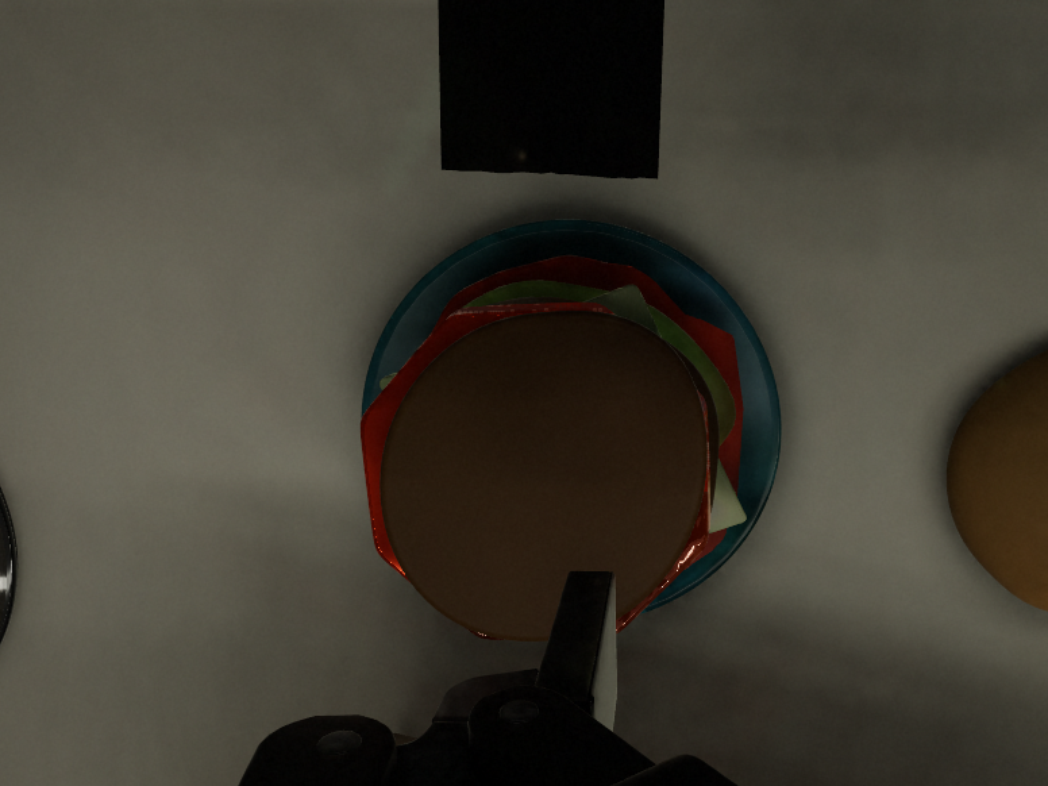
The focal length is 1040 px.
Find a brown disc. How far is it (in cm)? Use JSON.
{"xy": [588, 422], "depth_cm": 19.1}
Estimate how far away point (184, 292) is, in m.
0.247
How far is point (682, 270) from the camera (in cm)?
23.7
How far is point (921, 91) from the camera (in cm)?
23.6
